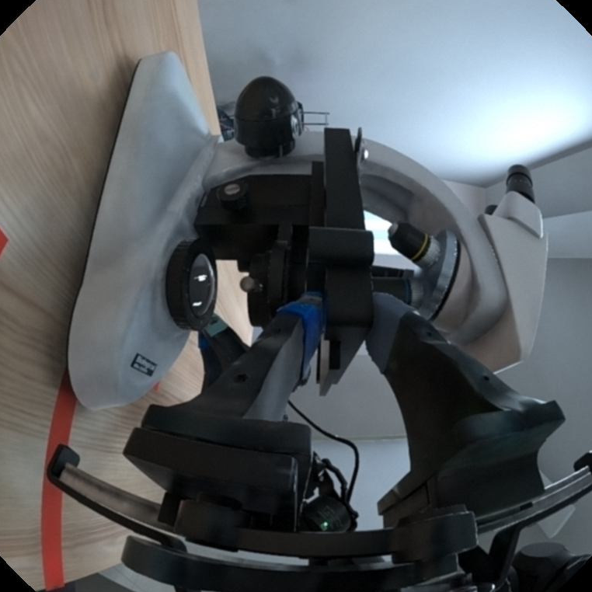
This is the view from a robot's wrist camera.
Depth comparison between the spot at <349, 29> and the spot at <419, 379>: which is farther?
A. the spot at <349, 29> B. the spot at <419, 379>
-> A
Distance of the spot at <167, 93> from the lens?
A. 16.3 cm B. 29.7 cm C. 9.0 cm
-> A
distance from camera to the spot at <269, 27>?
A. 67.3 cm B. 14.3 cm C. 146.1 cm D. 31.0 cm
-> A
